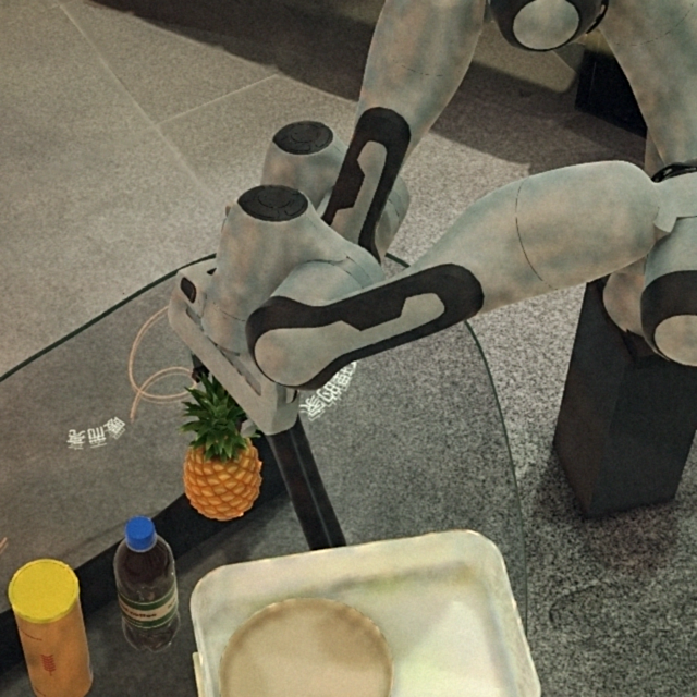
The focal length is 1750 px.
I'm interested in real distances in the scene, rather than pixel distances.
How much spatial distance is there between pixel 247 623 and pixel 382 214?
1.628 ft

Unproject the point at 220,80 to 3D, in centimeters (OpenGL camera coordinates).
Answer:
(-22.6, 47.4, -309.6)

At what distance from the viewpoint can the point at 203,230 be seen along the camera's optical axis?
9.450ft

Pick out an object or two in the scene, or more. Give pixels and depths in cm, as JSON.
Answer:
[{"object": "orange chips can", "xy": [35, 604], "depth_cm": 178.3}, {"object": "dark bottle", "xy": [156, 575], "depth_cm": 184.3}, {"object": "pineapple", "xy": [231, 480], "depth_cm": 201.1}]

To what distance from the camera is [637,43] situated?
186.9 cm

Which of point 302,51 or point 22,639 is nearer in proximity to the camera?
point 22,639

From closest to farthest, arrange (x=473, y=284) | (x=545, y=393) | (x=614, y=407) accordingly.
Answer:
1. (x=473, y=284)
2. (x=614, y=407)
3. (x=545, y=393)

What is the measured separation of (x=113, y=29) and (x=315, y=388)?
5.303 feet

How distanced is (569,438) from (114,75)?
110.1 cm

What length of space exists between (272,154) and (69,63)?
3.817 feet

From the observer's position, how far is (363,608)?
201.5cm

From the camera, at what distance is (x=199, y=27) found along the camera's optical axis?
317.7cm

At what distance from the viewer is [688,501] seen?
258.1 cm

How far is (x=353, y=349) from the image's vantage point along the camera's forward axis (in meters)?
1.68

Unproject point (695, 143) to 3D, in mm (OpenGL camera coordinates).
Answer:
(384, 227, -1938)

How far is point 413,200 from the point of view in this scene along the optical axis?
2.93 meters

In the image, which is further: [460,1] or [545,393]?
[545,393]

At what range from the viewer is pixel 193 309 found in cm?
188.8
